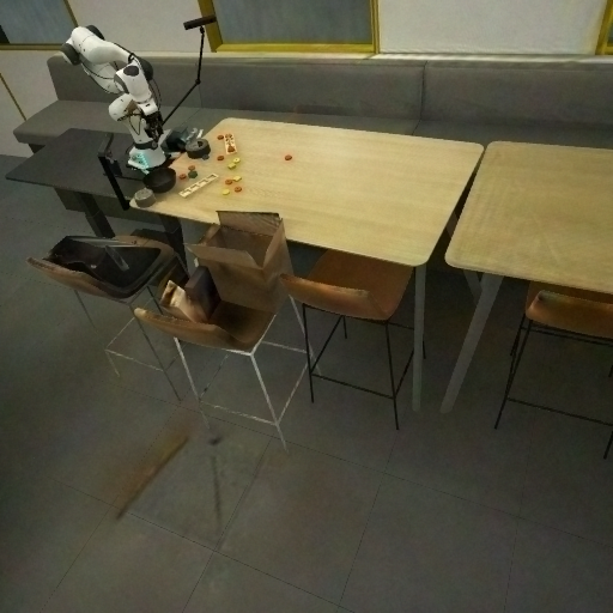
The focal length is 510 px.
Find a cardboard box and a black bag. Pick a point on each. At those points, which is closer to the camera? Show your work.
Cardboard box: at (246, 280), depth ≈ 212.7 cm
Black bag: at (115, 265), depth ≈ 238.1 cm
Comparison: 212.7 < 238.1
Answer: cardboard box
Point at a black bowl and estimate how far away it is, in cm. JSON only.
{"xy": [168, 175], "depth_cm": 261.2}
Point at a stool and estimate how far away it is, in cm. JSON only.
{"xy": [357, 295], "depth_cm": 188.3}
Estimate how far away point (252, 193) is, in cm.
242.8
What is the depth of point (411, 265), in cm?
192.3
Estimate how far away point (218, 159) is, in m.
2.689
